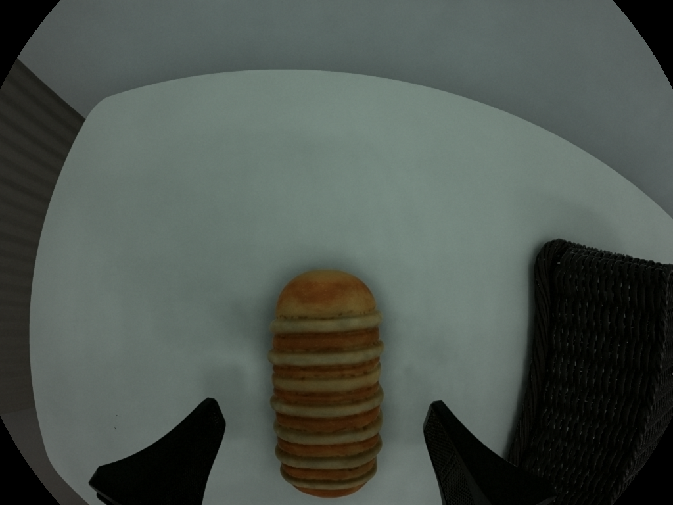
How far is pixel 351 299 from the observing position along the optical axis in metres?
0.127

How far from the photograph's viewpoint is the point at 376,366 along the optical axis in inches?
5.04

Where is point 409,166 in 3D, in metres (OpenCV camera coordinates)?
(0.053, -0.062, 0.175)

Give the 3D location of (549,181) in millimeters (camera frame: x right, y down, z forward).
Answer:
(194, -65, 173)

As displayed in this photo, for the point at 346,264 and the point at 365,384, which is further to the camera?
the point at 346,264

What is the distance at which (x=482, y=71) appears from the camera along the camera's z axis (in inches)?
6.50

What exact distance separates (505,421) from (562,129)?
29.8 cm

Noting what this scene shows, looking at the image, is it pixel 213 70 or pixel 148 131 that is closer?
pixel 148 131

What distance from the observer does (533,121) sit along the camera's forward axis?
0.648 feet

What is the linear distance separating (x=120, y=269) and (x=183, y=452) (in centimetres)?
17.0

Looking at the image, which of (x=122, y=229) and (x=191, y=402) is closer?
(x=191, y=402)

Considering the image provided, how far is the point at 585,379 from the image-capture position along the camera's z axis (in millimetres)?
95

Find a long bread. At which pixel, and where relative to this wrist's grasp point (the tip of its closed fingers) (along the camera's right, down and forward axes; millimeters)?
[342, 421], offset (10, 8, 10)

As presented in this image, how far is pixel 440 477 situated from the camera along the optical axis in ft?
0.247

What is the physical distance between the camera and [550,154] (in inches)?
7.03

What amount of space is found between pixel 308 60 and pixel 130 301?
0.266 metres

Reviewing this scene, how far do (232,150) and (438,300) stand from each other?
186 mm

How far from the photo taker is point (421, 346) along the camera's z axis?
0.151 metres
